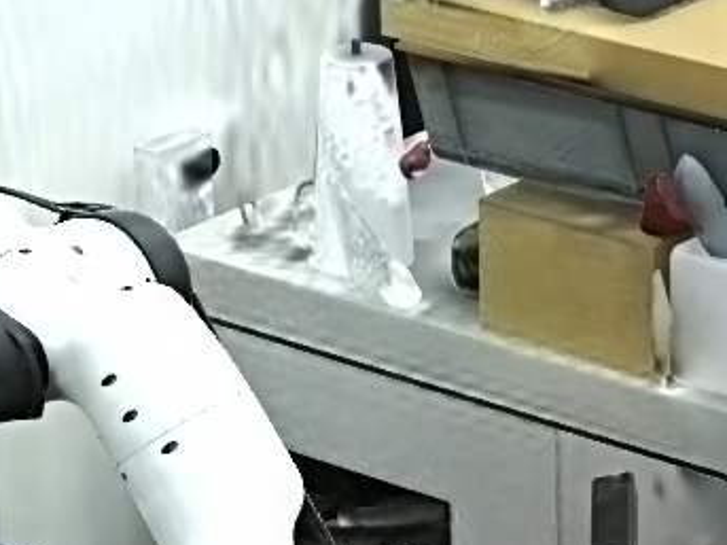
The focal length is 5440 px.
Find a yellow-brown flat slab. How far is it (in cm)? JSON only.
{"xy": [645, 60], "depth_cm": 435.8}
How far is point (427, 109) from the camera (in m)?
4.568
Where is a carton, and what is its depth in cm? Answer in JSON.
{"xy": [619, 276], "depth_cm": 442.3}
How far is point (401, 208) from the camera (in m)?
4.678
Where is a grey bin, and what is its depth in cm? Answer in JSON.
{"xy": [526, 124], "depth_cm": 448.7}
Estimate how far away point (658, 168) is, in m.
4.403
